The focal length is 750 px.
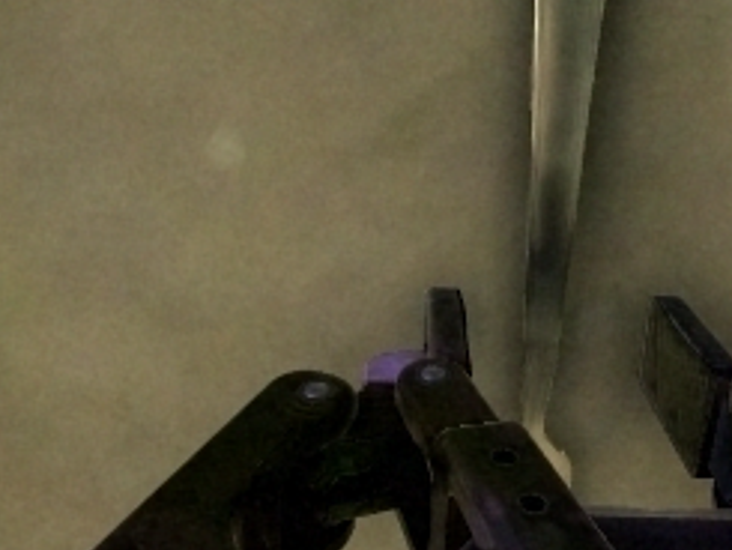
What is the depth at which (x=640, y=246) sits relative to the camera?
17.3 cm

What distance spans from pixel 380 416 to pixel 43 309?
10.6cm

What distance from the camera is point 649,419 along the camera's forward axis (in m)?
0.189

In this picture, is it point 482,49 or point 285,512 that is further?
point 482,49

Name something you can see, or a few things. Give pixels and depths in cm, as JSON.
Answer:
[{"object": "fork", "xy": [563, 46], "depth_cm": 15.2}]

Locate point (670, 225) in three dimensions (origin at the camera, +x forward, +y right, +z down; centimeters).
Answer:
(17.0, 7.1, -1.2)

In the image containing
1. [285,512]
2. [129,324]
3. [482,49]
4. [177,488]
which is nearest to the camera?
[177,488]

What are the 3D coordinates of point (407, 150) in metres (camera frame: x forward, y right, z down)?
(0.168, 0.010, -0.028)

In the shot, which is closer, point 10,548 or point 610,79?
point 610,79

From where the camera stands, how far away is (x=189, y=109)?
168 millimetres

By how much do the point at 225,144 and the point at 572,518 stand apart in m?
0.118

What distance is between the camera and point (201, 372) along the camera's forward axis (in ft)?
0.627

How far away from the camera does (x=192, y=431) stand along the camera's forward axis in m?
0.198

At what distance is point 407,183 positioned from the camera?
0.171 m

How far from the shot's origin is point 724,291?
0.175 m

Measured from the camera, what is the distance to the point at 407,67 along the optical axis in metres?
0.161

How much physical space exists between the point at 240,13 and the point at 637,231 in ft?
0.332

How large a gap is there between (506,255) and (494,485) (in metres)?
0.095
